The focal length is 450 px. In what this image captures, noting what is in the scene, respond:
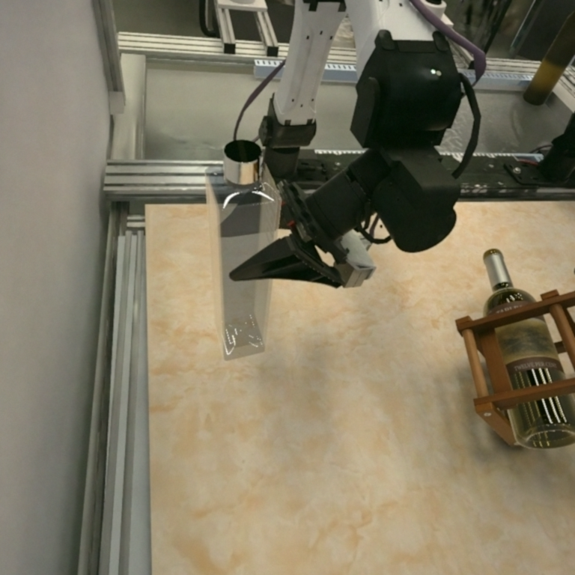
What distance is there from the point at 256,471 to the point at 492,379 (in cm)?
30.3

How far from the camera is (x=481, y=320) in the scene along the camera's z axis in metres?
0.571

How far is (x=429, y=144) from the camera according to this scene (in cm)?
41.4

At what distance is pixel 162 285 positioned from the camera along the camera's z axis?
2.179 ft

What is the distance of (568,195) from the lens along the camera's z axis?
3.254ft

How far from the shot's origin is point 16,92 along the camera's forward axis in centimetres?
42.7

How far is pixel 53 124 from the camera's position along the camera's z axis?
53.8 centimetres

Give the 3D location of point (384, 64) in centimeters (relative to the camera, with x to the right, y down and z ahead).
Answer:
(8.0, -18.5, 37.0)

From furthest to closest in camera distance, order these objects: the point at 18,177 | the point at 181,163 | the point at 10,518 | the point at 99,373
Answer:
the point at 181,163, the point at 99,373, the point at 18,177, the point at 10,518

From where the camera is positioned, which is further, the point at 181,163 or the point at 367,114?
the point at 181,163

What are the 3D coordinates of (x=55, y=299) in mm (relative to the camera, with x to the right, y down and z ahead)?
(-277, 14, 535)

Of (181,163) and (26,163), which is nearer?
(26,163)

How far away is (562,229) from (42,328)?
91.9 centimetres

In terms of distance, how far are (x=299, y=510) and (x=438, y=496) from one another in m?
0.169

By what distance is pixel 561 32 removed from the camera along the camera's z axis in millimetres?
1171

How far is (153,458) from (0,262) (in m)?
0.269

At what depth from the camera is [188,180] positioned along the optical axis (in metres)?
0.811
